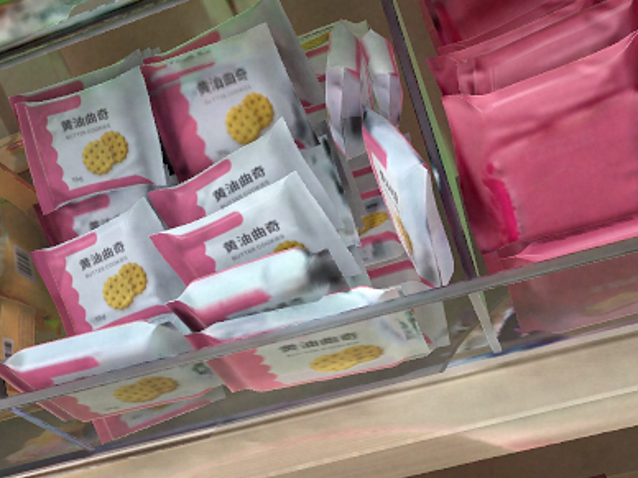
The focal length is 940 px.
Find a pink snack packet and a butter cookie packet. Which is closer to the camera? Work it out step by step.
Pink snack packet: pixel (604, 122), depth ≈ 34.5 cm
Butter cookie packet: pixel (226, 293), depth ≈ 38.7 cm
Depths: 34.5 < 38.7
Answer: pink snack packet
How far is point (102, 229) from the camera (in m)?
0.446
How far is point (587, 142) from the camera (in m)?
0.348
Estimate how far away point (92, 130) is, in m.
0.448
